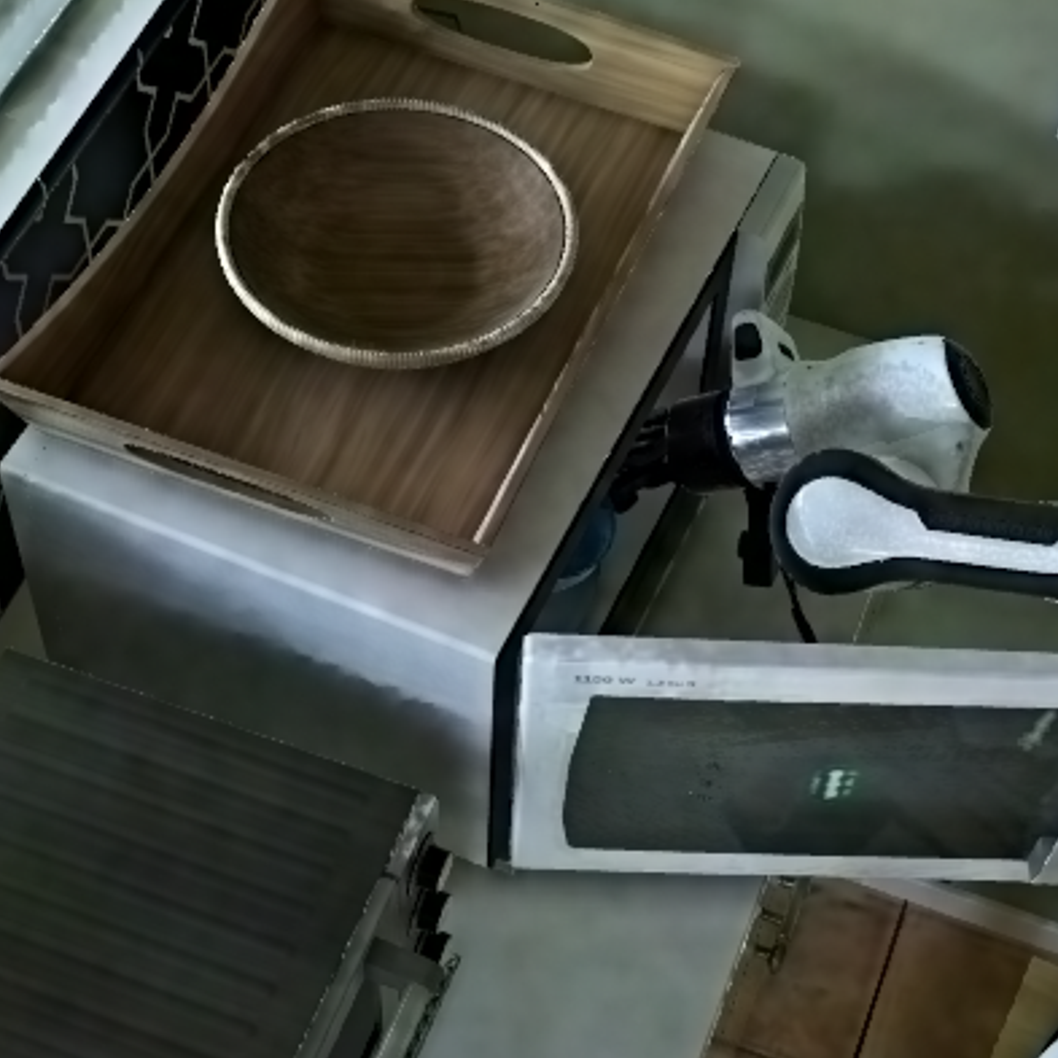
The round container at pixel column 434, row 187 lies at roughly 1.6 m from the camera.
